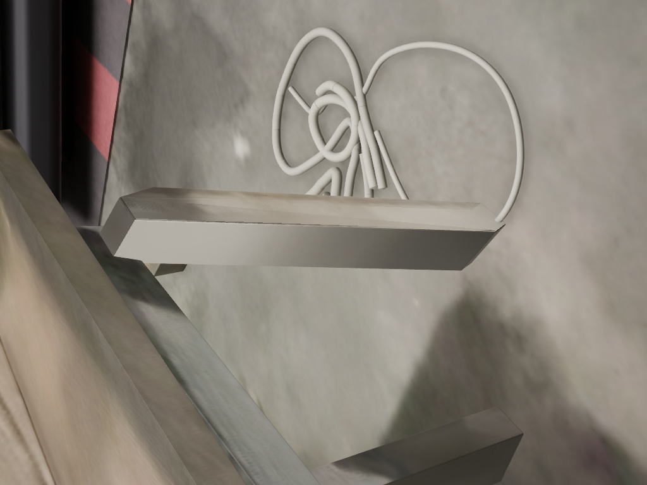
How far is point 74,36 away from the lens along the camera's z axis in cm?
130.9

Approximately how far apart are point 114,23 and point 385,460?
27.46 inches

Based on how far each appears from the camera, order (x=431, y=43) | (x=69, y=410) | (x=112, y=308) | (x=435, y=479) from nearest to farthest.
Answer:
(x=112, y=308)
(x=69, y=410)
(x=435, y=479)
(x=431, y=43)

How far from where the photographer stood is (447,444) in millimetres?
749

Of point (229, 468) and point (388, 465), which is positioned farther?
point (388, 465)

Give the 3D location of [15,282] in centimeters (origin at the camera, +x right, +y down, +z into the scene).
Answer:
(-21.6, 2.8, 73.8)

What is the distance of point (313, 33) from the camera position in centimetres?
90.1

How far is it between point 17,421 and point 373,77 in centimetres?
38.2

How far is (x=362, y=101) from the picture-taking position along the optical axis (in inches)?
33.99

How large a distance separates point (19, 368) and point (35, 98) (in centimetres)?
54.3

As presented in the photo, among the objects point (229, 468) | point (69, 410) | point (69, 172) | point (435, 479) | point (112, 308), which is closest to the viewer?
point (229, 468)

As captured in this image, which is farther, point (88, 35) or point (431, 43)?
point (88, 35)

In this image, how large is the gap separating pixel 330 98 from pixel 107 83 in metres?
0.46

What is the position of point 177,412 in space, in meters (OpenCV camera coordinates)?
(-0.082, 0.096, 0.595)

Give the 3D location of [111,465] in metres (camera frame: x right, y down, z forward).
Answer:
(-0.130, 0.137, 0.647)

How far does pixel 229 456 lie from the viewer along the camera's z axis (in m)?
0.62

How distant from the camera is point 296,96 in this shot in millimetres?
941

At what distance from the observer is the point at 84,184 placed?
53.35 inches

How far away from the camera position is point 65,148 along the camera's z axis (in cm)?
136.7

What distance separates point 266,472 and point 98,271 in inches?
6.71

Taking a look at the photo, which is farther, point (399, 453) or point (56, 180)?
point (56, 180)

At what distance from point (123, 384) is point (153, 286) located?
0.422 feet

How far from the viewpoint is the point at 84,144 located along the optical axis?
1.33 m
